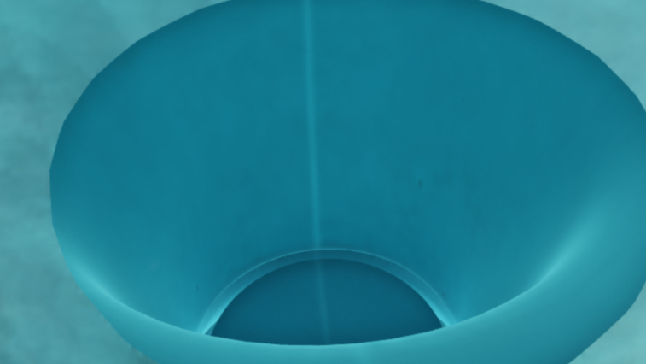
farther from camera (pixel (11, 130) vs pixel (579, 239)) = pixel (579, 239)
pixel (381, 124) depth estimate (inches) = 3
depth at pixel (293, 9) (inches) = 3
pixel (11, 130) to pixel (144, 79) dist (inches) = 2
